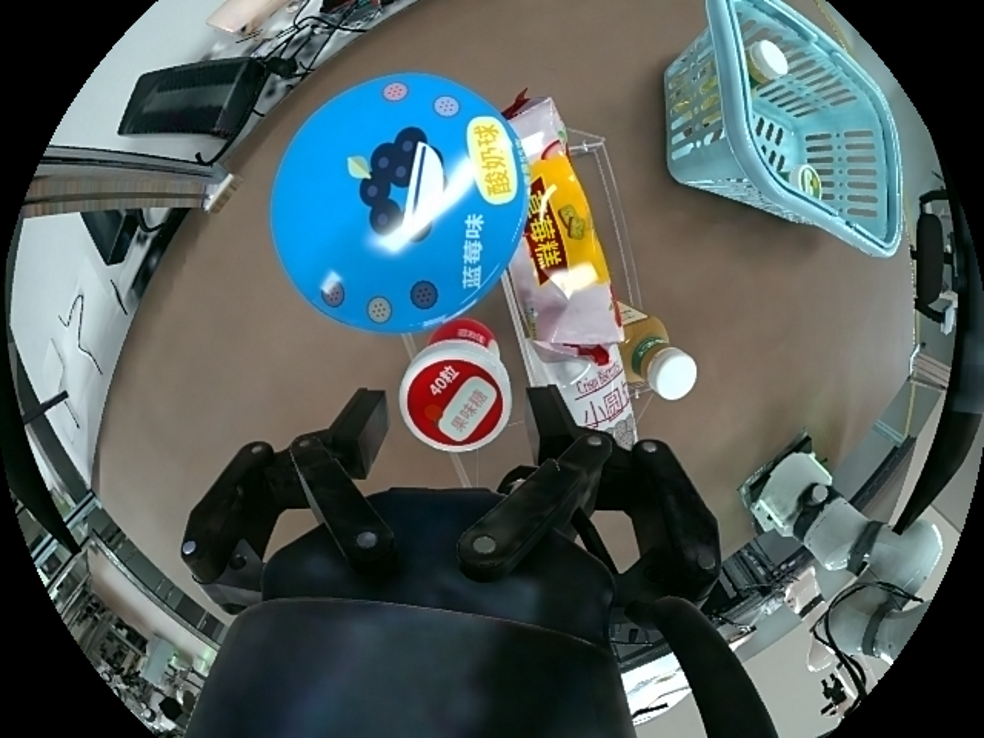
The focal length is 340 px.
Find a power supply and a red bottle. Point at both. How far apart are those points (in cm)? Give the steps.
Power supply: at (214, 111), depth ≈ 24.0 cm
Red bottle: at (445, 398), depth ≈ 16.0 cm
Difference across the image ≈ 47.1 cm
Depth difference = 24.0 - 16.0 = 8.0 cm
Straight-line distance = √(difference across the image² + depth difference²) = √(47.1² + 8.0²) = 47.8 cm
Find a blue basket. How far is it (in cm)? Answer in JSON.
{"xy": [738, 116], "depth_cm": 15.4}
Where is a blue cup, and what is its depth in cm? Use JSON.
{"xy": [408, 177], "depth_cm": 9.8}
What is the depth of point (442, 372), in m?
0.156
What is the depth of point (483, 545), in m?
0.064
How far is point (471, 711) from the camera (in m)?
0.021
